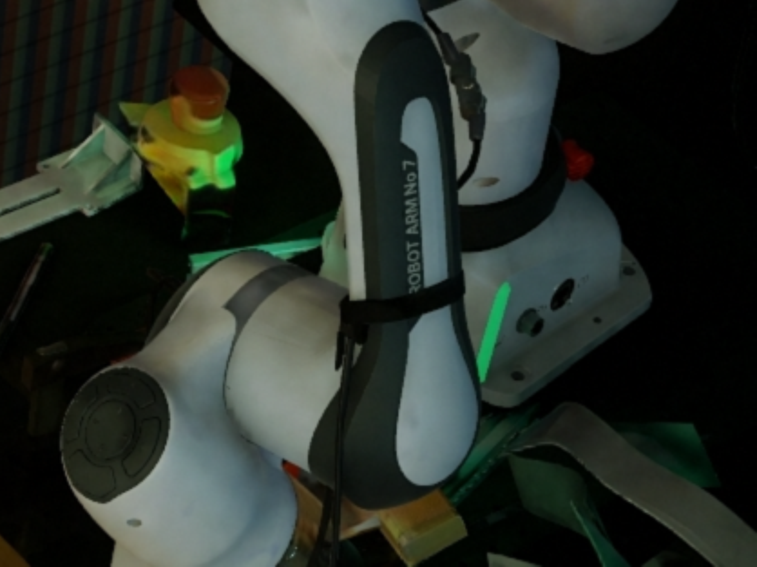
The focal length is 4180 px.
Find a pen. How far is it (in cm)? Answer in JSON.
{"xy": [26, 294], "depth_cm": 268.8}
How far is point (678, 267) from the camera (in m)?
2.72
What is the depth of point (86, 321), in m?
2.69
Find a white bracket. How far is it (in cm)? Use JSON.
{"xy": [91, 185], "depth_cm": 277.7}
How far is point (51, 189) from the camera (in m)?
2.78
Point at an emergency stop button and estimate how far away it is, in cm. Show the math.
Position in the image: (196, 140)
Opposite edges: (170, 83), (220, 245)
Apparent size = √((220 − 170)² + (245 − 83)²) = 170 px
True size ≈ 11.3 cm
Depth = focal length × true size ÷ apparent size = 4180 × 11.3 ÷ 170 = 277.8 cm
